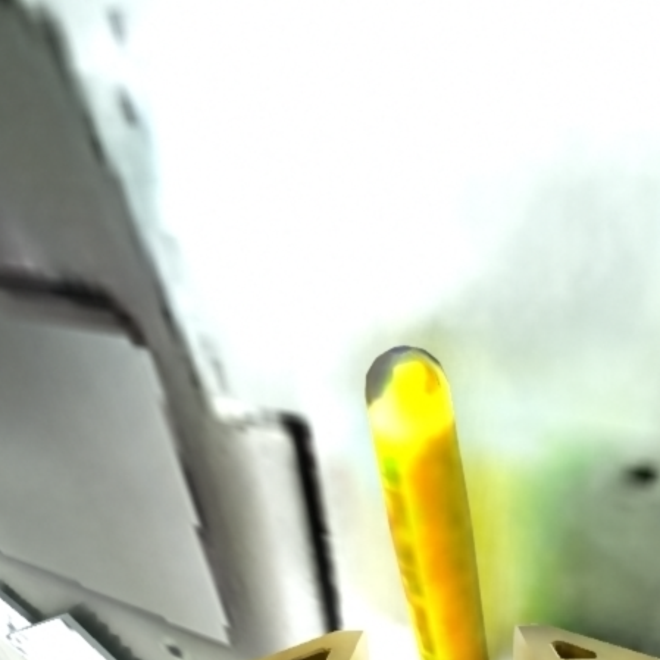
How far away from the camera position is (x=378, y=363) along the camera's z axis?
2.52 inches

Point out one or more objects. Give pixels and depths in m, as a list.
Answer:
- yellow tapered stick [447,585]: 0.067 m

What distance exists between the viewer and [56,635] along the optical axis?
0.533ft

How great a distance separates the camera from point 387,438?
0.06 metres

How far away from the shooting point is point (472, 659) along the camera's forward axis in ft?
0.24
